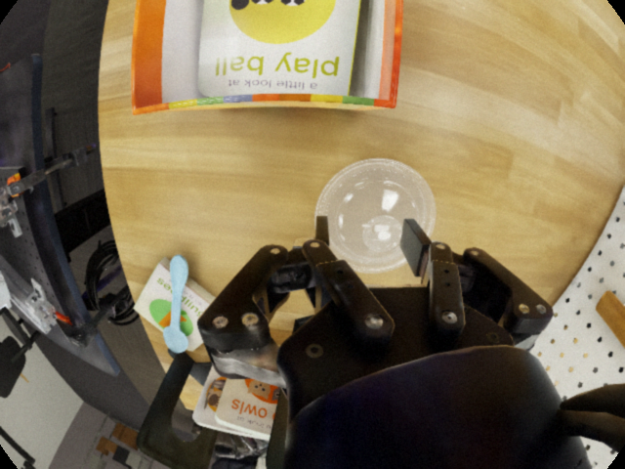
| distance, fingertips to the light blue spoon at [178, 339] | 25.1 cm |
| point [559, 235] L/R of the jaws | Right |
| end-effector offset to point [173, 264] | 16.3 cm to the left / 4.7 cm down / 1.8 cm forward |
